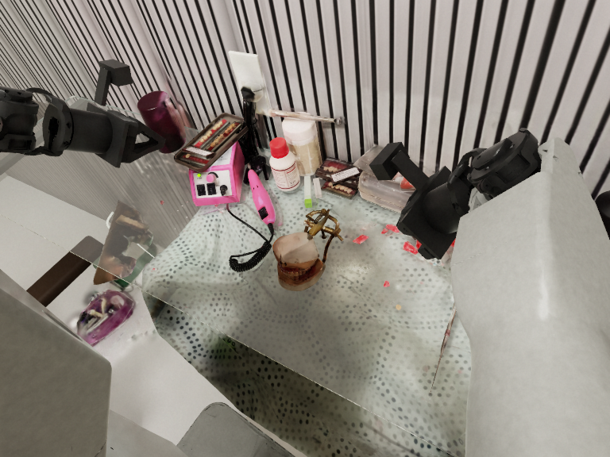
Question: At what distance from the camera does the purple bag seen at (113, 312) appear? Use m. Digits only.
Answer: 1.522

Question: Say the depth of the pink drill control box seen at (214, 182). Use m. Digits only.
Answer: 0.745

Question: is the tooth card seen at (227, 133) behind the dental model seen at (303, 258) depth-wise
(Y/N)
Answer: Y.

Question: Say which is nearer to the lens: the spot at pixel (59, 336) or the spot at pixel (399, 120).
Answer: spot at pixel (59, 336)

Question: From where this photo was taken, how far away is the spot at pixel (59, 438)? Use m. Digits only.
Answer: 0.265

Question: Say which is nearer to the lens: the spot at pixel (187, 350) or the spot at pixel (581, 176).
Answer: spot at pixel (581, 176)

